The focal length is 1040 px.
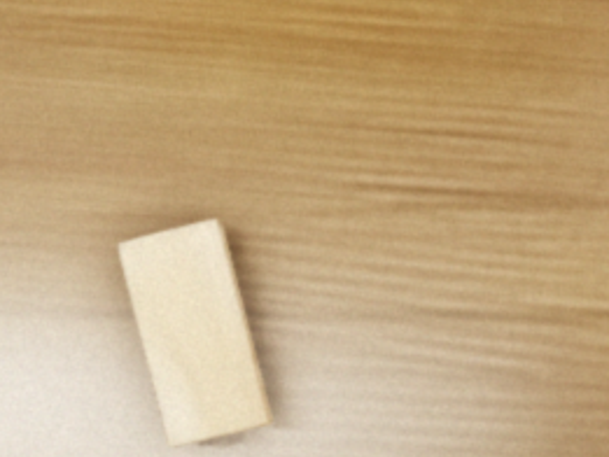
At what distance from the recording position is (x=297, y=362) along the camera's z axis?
1.002 ft

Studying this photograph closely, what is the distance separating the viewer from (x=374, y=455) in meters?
0.299

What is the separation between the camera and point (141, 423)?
0.304 metres

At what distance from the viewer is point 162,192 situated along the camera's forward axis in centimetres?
31.7

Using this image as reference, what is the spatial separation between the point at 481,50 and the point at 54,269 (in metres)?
0.146

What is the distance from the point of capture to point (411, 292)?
30.8 centimetres

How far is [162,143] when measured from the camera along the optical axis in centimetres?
31.9

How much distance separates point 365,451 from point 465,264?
0.207 ft

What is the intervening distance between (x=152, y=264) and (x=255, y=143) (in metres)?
0.050

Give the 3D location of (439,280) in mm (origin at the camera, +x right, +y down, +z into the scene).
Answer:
(41, 16, 308)

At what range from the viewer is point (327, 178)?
31.5 cm

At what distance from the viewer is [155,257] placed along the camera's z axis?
29.8 cm

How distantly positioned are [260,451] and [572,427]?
9.2 cm

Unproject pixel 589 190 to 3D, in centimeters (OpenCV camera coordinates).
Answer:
(8.6, -1.2, 31.1)
